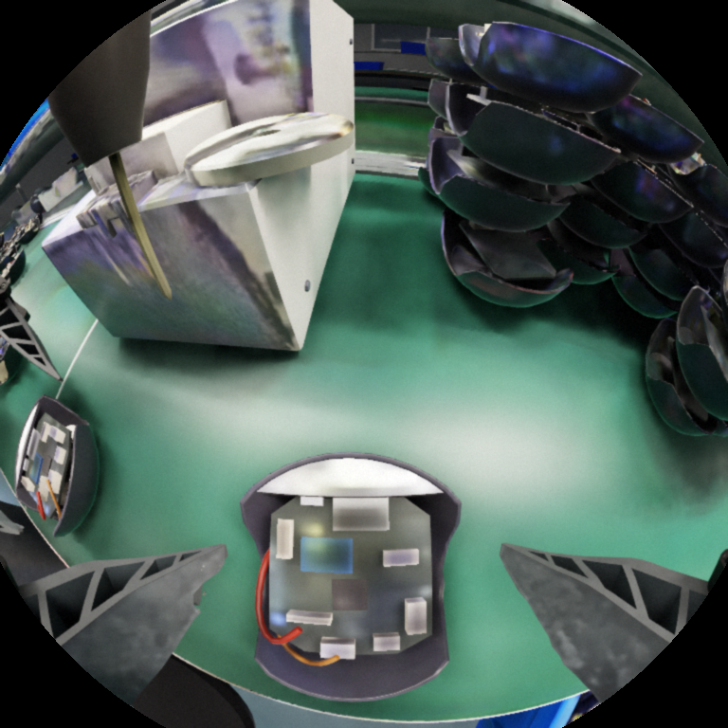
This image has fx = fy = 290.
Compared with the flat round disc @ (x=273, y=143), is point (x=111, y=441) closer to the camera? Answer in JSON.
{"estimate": false}
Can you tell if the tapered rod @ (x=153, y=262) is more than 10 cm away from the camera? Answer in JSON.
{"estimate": false}
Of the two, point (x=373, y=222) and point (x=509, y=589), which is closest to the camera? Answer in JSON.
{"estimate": "point (x=509, y=589)"}
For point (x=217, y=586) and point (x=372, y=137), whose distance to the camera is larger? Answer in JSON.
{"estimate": "point (x=372, y=137)"}
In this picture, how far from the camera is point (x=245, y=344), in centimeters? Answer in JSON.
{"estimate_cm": 12.4}
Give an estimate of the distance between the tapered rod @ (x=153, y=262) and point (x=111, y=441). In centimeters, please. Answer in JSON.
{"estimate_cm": 11.6}
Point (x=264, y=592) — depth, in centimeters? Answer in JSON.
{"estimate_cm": 7.3}
